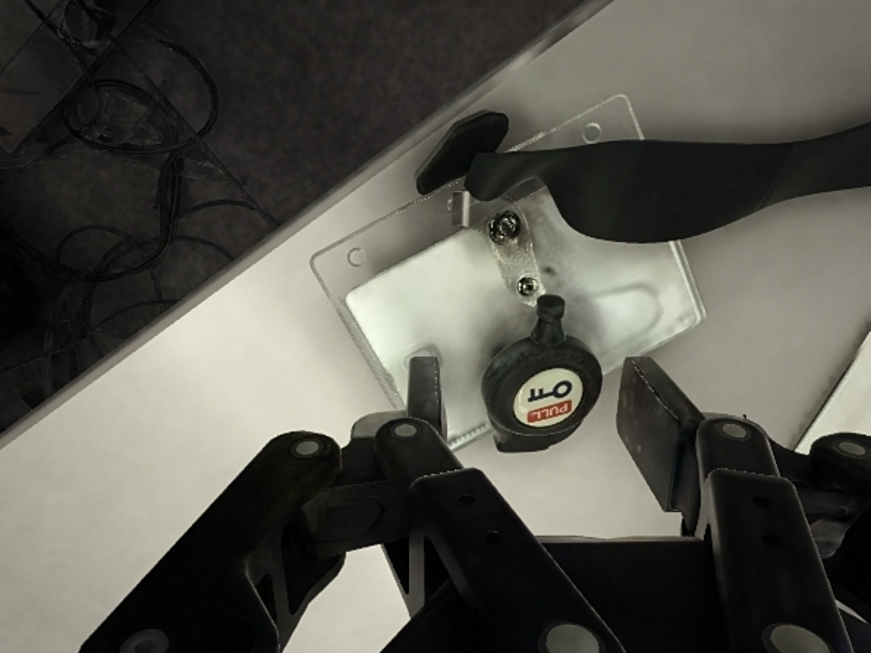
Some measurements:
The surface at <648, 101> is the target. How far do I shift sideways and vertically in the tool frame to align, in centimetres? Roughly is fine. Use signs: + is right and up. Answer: (+3, +7)
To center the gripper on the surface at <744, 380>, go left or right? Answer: right
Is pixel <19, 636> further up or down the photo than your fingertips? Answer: down
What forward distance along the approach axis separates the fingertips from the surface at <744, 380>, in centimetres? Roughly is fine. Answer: 2
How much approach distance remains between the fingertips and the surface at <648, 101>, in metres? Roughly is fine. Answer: 0.02
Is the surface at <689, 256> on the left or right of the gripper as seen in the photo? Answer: right
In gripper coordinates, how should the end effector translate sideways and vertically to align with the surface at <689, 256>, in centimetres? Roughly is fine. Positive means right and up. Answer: (+5, +3)
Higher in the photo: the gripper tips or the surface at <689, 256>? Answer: the surface at <689, 256>
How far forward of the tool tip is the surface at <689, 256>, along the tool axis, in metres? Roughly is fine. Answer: 0.02
